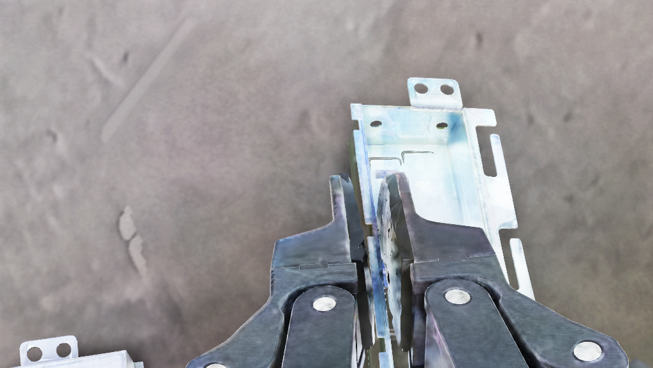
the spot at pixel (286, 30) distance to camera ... 0.21 meters.
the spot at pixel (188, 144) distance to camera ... 0.20 meters.
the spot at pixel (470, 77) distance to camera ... 0.22 meters.
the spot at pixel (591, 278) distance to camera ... 0.20 meters.
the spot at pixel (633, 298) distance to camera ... 0.20 meters.
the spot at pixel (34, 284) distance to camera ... 0.18 meters.
